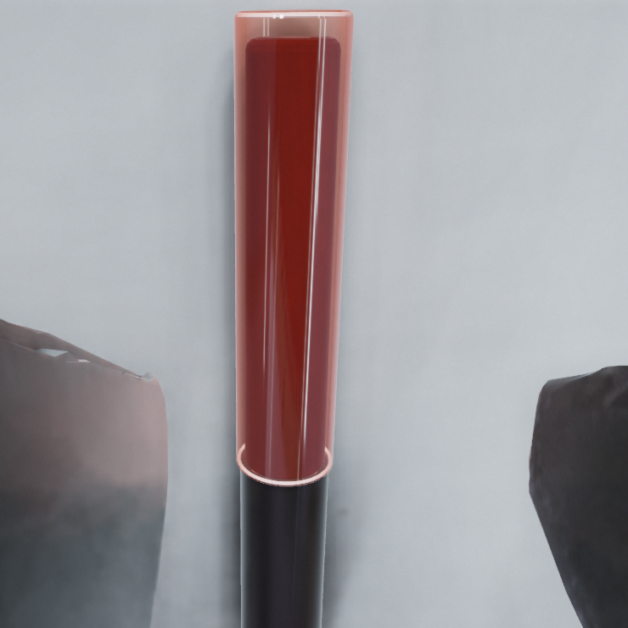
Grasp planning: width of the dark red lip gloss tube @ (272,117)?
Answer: 1.4 cm.
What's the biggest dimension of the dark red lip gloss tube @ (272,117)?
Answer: 6.4 cm.
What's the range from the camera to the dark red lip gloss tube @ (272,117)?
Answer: 9.4 cm.
